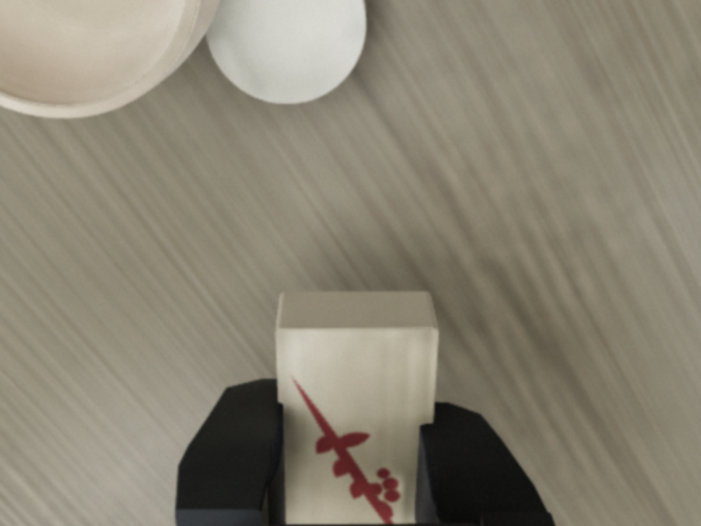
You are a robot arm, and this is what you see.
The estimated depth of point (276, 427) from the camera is 5.8 in.
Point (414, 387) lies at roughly 6.1 in from the camera.
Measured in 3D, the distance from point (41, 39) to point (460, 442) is 4.0 in.
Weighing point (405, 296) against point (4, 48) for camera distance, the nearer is point (4, 48).
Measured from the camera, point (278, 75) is 6.1 in away.
